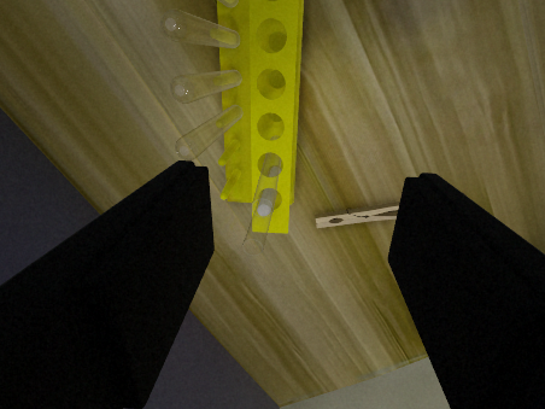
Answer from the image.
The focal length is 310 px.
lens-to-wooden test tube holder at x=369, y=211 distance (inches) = 14.3
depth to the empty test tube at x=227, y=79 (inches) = 10.0
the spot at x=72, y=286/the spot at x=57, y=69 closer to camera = spot at x=72, y=286
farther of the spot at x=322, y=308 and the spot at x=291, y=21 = spot at x=322, y=308
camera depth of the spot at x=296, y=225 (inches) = 15.4
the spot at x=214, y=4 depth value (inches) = 12.0
